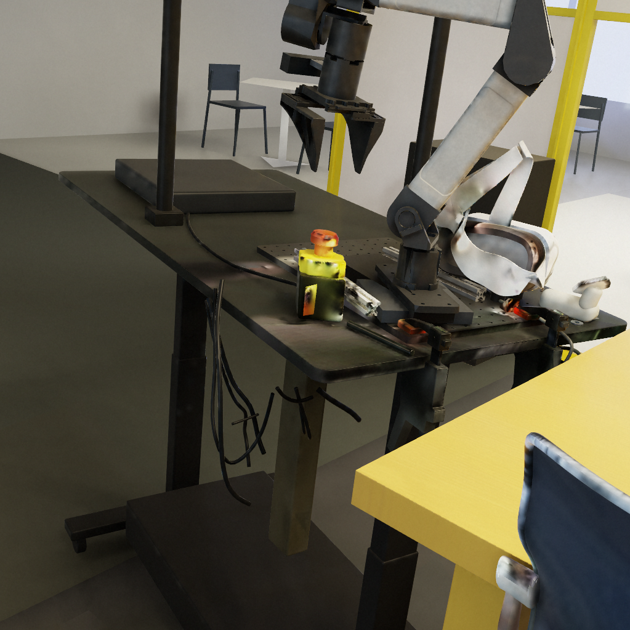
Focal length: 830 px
The stop button at pixel (x=323, y=263) appears at a camera distance of 1.17 metres.
The direct distance between the headset at pixel (x=508, y=265) and pixel (x=513, y=442) works out to 0.43 metres.
Comparing how far pixel (x=359, y=551) and pixel (x=502, y=343) are from the camera, the farther is pixel (x=359, y=551).
